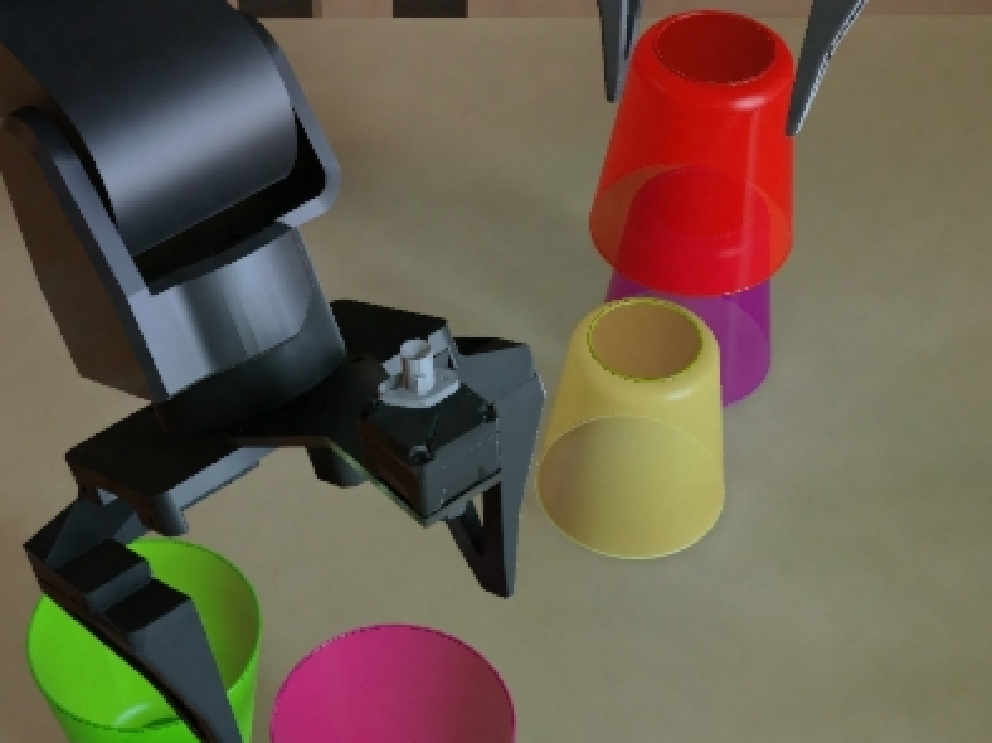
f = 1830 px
Prompt: Check the length of the red plastic cup at (660,210).
Response: approx. 10.3 centimeters

Prompt: Please tell me how long the yellow plastic cup at (645,353) is.
Response: approx. 10.4 centimeters

Prompt: Let me know whether the red plastic cup at (660,210) exceeds 10 centimeters in width.
Response: no

Prompt: I'm wondering whether the yellow plastic cup at (645,353) is less wide than 10 centimeters.
Response: yes

Prompt: Say the depth of the yellow plastic cup at (645,353).
Response: approx. 68.8 centimeters

Prompt: Tell me the distance from the viewpoint to the red plastic cup at (660,210).
Response: approx. 65.6 centimeters

